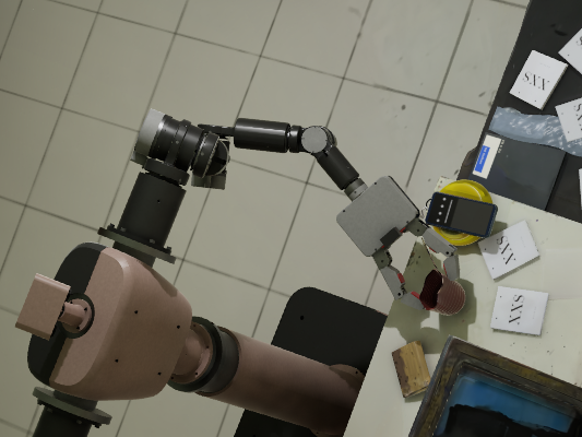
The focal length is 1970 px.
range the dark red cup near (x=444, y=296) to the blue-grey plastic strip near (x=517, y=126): 0.44 metres
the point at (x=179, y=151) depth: 3.94 metres
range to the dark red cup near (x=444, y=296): 4.07 metres
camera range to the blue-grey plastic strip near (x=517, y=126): 4.25 metres
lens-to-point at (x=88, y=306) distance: 3.87 metres
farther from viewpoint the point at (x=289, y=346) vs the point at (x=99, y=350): the point at (x=289, y=346)
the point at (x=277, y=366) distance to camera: 4.40 metres
